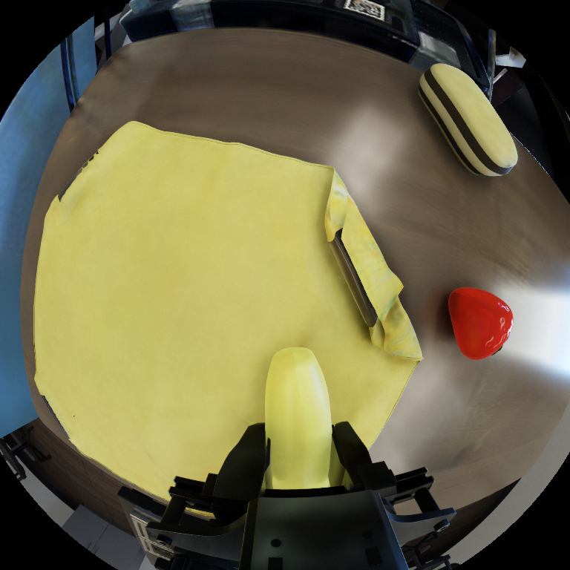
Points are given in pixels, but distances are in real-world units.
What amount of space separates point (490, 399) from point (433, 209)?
0.564ft

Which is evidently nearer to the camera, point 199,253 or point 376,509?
point 376,509

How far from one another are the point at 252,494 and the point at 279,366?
46 millimetres

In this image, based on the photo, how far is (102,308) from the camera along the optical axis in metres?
0.114

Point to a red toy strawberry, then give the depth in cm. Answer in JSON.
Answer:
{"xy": [482, 309], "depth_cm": 8.8}

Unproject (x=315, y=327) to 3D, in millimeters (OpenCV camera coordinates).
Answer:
(16, 22, 115)

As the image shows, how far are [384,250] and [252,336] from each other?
84 mm

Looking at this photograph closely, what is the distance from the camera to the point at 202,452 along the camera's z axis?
120 millimetres

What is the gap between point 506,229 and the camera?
0.376ft

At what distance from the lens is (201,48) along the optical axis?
10.4 cm

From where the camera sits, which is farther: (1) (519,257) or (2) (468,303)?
(1) (519,257)

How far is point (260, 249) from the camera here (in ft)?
0.372

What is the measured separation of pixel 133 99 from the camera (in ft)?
0.350

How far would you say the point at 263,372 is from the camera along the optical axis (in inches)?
4.61

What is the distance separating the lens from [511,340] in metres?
0.120

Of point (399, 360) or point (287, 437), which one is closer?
point (287, 437)

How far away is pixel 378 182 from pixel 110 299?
17.7cm

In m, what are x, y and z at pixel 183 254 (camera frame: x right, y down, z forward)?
(-0.054, -0.016, 0.113)
